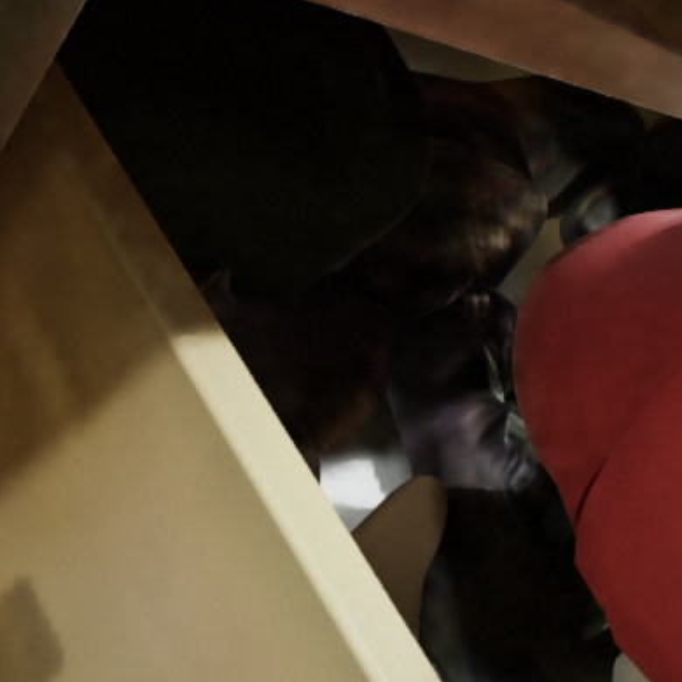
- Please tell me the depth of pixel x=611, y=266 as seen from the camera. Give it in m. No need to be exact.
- It's about 0.19 m away.
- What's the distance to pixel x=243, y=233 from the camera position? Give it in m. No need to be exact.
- I'd estimate 0.30 m.
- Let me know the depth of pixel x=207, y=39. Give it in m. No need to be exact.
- Roughly 0.30 m.
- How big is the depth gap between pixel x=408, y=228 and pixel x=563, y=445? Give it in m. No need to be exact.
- 0.22 m behind.
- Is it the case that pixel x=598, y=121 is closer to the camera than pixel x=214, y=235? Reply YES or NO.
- NO
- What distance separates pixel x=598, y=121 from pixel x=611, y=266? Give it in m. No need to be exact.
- Approximately 0.45 m.
